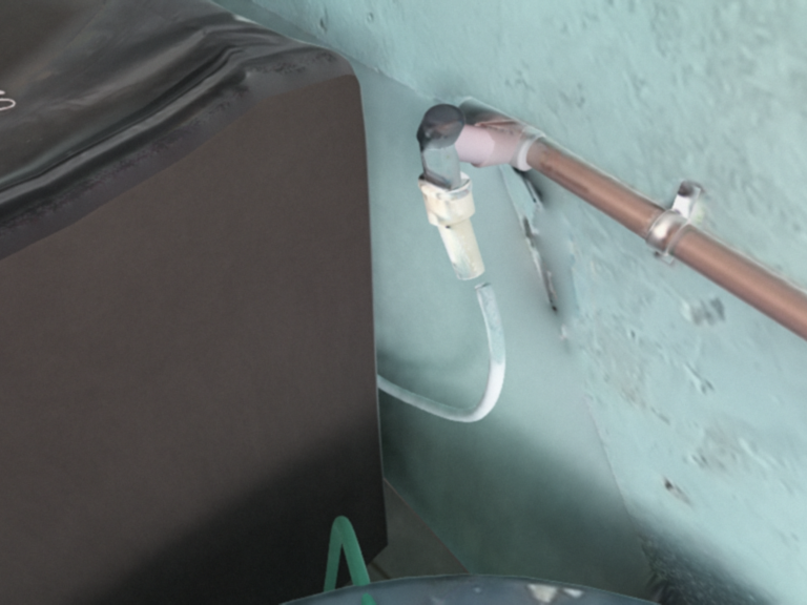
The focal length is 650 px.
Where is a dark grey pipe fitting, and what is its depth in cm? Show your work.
Pixel: (434, 138)
Edge pixels: (424, 194), (465, 120)
Size in pixels = √((465 - 424)² + (194 - 120)²) = 85 px
Actual size ≈ 6.0 cm
Distance from the camera = focal length × actual size / size in pixels = 650 × 6.0 / 85 = 45.9 cm
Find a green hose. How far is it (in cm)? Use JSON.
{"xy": [353, 556], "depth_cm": 57.9}
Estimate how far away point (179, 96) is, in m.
0.442
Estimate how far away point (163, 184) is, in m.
0.426
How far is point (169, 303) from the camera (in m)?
0.485
